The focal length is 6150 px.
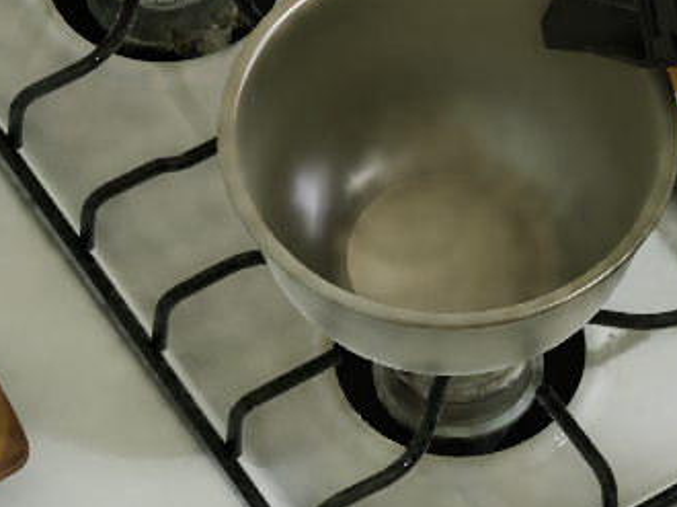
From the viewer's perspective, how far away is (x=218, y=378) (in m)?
2.476

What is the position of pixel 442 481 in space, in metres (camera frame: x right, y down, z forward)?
(0.041, 0.091, 2.448)

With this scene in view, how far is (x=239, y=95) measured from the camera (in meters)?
2.361

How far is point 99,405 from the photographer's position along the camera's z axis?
2.441 m

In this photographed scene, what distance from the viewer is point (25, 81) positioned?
2.558 meters

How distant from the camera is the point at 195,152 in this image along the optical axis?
248.1cm

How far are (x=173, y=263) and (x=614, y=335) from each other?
0.183m

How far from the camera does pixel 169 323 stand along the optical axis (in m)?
2.447

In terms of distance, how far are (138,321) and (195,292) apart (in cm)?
3.4

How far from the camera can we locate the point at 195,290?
243.9 centimetres

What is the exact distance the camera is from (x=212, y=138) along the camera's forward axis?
8.155ft

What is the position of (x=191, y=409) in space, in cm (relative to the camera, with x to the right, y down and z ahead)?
(-5.8, 6.2, 243.7)
